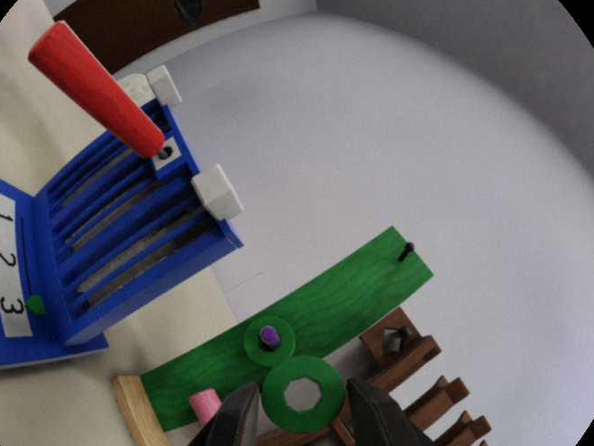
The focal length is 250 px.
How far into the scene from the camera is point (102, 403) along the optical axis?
0.309 feet

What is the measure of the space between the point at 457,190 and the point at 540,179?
0.556 m

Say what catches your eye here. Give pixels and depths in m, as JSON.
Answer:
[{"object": "green ring", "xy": [334, 391], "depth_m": 0.072}]

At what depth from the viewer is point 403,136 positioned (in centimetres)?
89.5

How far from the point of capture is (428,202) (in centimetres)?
73.2

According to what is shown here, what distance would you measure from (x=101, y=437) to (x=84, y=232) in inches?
5.08

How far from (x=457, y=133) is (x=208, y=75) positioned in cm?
155.4

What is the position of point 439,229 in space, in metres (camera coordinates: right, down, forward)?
(0.444, 0.017, 0.681)

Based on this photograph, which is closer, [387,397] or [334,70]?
[387,397]

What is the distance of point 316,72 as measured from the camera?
123.2 cm

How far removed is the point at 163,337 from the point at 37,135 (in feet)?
0.890

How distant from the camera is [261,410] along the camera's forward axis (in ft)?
0.407

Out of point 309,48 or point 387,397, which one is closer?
point 387,397

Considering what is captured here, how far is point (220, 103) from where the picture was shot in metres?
1.173

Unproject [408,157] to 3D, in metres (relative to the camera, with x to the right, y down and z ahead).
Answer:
(0.415, -0.247, 0.837)

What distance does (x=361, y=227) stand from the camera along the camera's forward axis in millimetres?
715

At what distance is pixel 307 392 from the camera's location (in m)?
0.128

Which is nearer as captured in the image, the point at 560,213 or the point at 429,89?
the point at 560,213
